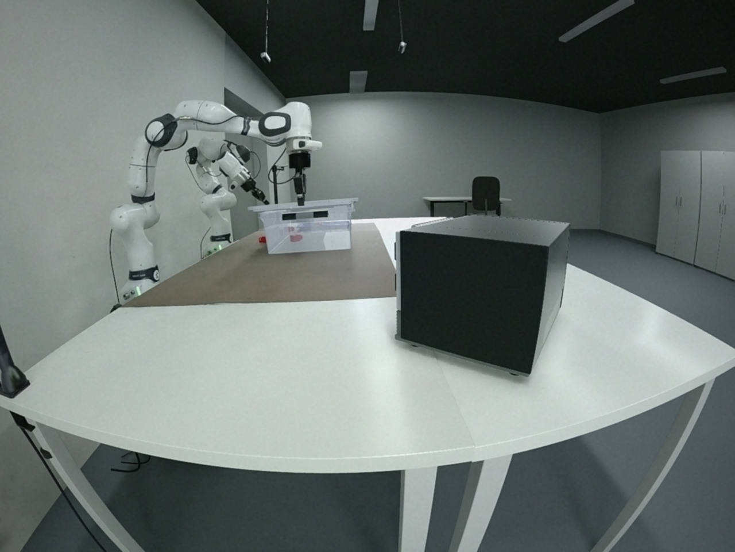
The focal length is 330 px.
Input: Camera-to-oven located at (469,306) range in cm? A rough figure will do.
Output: 43 cm
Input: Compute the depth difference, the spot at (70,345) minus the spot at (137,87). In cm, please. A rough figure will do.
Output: -91 cm
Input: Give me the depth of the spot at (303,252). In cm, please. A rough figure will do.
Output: 133 cm
